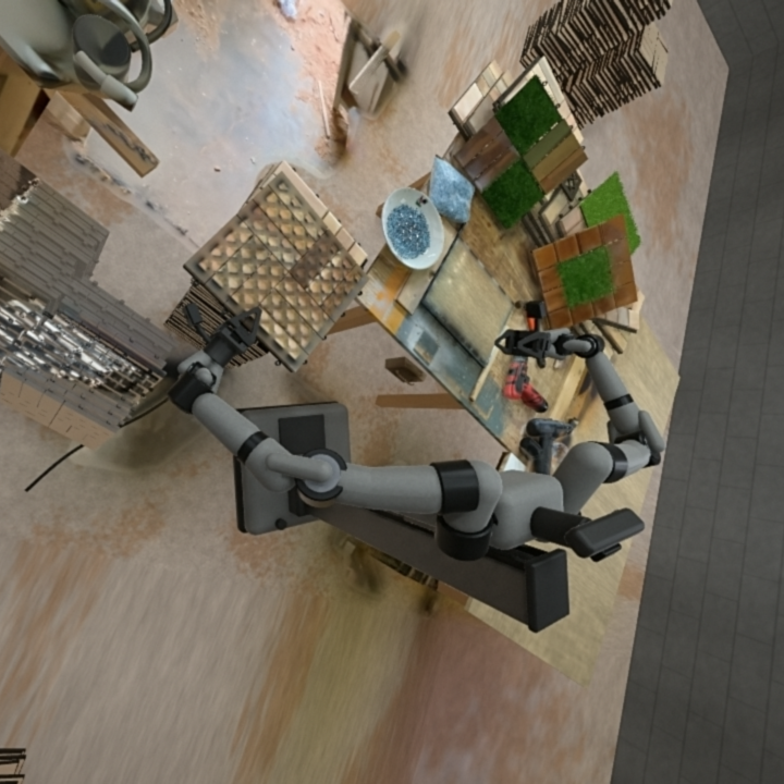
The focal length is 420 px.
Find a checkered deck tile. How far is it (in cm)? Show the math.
Location: (507, 194)
Edges: (491, 117), (555, 187)
Size in pixels = sqrt((555 - 491)^2 + (187 - 117)^2) = 95 px
Actual size: about 29.7 cm
Distance from the camera = focal length * actual size / size in pixels = 420 * 29.7 / 95 = 131.3 cm
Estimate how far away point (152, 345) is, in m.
1.210
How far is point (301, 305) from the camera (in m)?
0.944
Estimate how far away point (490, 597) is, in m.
0.844
